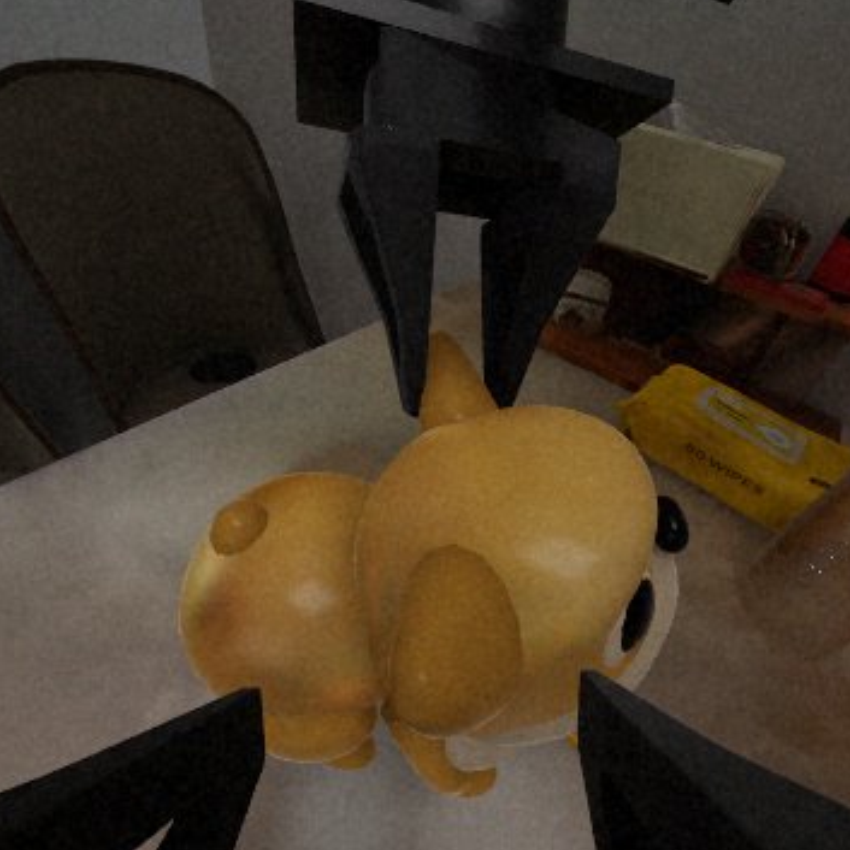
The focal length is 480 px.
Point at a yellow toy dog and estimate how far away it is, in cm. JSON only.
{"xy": [463, 641], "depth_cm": 8.7}
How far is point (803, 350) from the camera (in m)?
0.568
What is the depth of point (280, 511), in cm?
14.4
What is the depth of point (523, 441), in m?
0.131
